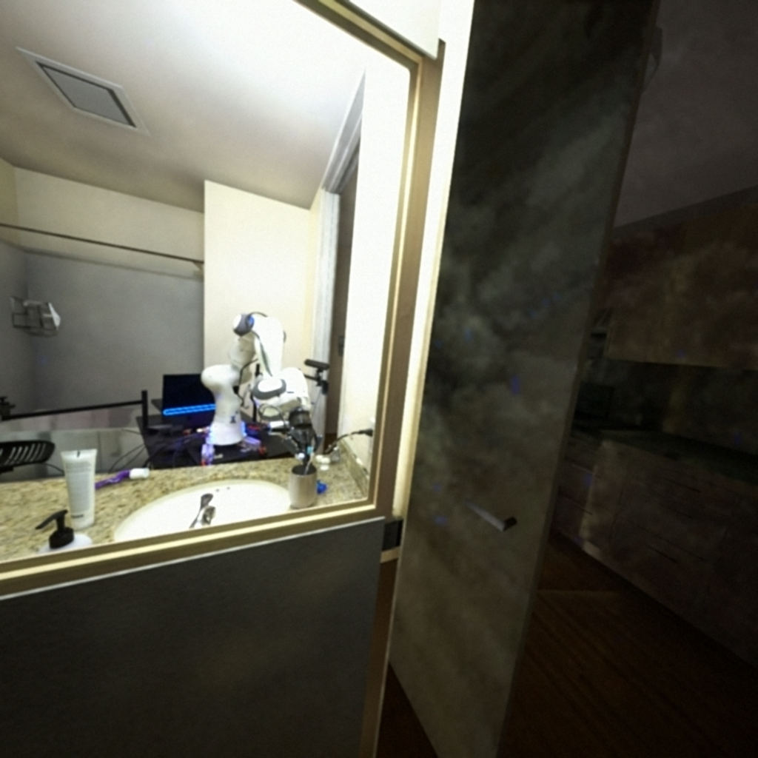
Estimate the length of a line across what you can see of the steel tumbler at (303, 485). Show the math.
Actual span ~ 8.5 cm
Edge pixels: (288, 484), (317, 487)
Span in pixels = sqrt((317 - 288)**2 + (487 - 484)**2) = 29 px
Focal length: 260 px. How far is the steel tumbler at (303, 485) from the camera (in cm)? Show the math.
Distance = focal length * actual span / span in pixels = 260 * 8.5 / 29 = 76.2 cm
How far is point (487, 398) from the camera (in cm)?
70.9
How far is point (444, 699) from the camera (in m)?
0.833
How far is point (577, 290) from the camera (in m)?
0.533
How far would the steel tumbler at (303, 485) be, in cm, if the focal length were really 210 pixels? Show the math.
Distance = focal length * actual span / span in pixels = 210 * 8.5 / 29 = 61.6 cm
